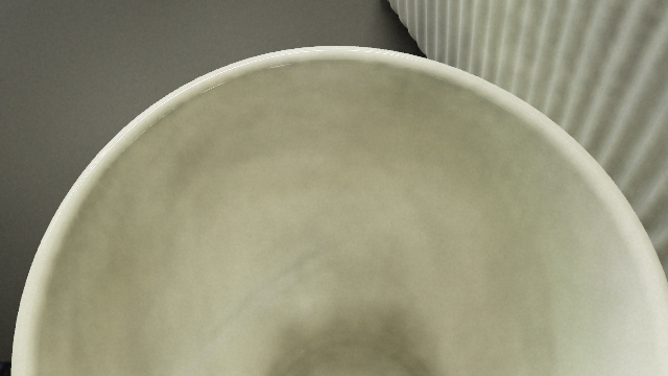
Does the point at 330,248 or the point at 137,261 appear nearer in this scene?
the point at 137,261

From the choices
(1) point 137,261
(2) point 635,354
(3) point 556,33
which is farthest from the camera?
(3) point 556,33

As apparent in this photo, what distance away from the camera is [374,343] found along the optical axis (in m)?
0.191

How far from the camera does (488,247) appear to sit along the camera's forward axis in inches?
5.08

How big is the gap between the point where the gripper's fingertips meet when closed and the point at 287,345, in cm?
7.4

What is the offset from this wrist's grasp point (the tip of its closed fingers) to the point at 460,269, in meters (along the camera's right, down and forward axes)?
(0.026, -0.010, 0.029)

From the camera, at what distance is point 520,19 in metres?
0.155

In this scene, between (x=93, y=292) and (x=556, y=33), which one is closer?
(x=93, y=292)

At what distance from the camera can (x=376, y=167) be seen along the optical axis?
0.421 feet

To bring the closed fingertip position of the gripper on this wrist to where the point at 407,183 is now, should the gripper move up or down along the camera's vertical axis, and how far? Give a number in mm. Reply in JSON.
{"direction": "up", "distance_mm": 27}

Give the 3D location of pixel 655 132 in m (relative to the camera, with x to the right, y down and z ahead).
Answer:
(0.056, -0.010, 0.124)

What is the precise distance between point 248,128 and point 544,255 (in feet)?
0.167

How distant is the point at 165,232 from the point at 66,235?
0.95 inches

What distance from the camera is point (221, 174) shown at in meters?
0.120

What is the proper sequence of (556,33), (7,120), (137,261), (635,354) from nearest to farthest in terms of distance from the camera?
(635,354)
(137,261)
(556,33)
(7,120)

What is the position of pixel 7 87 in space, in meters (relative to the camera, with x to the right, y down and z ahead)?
(-0.109, -0.034, 0.240)

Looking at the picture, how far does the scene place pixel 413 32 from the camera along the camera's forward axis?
0.770ft

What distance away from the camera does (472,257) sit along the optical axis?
13.7 centimetres

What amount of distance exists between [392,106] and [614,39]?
43 millimetres

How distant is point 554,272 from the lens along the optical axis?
0.368 feet

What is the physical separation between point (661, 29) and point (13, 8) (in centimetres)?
22.2

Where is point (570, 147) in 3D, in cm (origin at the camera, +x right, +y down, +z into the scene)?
(3.2, -0.5, 9.8)

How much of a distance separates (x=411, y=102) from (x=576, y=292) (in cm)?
3.8

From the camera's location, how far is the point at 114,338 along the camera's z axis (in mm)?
111

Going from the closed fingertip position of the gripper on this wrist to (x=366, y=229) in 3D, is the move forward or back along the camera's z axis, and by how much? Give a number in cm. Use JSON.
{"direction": "forward", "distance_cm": 3.5}

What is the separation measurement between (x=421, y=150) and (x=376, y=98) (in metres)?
0.014

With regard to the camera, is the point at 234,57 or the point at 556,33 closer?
the point at 556,33
